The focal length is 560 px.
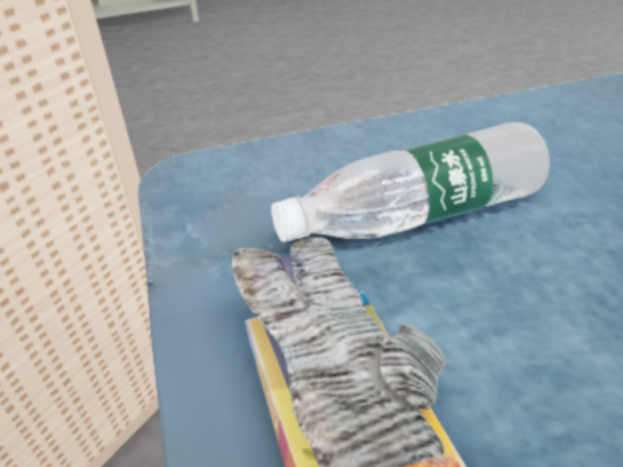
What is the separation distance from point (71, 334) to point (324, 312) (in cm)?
68.9

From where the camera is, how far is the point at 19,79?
0.67 metres

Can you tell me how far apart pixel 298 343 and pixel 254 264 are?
0.07m

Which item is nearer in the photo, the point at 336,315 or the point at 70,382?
the point at 336,315

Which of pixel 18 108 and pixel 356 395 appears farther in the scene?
pixel 18 108

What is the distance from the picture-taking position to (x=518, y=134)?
0.46 m

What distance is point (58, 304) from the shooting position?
2.741 feet

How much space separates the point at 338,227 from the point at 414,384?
17.4 centimetres

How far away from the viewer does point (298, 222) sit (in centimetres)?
42.2

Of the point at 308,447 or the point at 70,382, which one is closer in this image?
the point at 308,447

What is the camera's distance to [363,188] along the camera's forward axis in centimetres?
42.2

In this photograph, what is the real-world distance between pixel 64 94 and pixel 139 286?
37.0 cm

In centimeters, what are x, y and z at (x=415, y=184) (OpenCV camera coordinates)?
(7.9, -3.7, 42.9)

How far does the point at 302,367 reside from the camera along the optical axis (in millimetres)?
295

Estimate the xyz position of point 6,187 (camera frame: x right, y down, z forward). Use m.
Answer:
(-0.388, -0.058, 0.702)

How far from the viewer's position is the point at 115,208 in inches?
34.13

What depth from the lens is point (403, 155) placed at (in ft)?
1.45
